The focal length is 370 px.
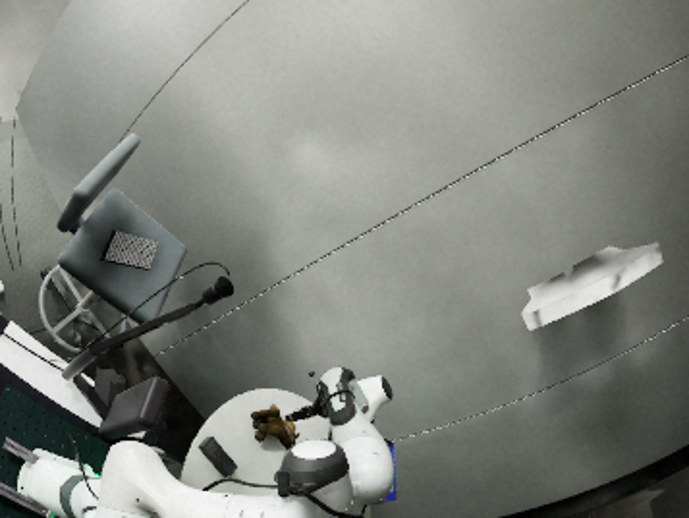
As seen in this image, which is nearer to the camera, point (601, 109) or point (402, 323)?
point (601, 109)

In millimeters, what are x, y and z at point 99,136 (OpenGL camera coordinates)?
(-1247, 630, -1501)

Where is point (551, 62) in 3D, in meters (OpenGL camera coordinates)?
(0.672, 0.641, -0.941)

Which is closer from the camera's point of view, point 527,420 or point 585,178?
point 585,178

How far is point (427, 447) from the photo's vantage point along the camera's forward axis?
1651mm

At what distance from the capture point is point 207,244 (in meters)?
1.54

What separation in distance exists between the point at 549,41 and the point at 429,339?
1.19 m

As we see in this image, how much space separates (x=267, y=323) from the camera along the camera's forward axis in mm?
1610

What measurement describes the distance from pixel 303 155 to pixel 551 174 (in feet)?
2.86

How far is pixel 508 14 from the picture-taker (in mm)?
920

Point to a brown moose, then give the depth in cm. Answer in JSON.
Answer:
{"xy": [275, 418], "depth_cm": 112.6}

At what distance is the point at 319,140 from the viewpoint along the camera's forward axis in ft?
4.10

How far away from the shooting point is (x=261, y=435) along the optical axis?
104.9 centimetres

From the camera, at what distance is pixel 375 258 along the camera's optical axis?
1.36m

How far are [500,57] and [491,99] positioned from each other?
0.496ft

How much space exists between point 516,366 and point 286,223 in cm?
110.7

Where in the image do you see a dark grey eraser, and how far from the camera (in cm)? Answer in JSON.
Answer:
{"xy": [222, 462], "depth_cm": 88.8}

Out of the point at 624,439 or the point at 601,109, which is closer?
the point at 601,109

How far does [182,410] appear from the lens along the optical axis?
6.415 ft
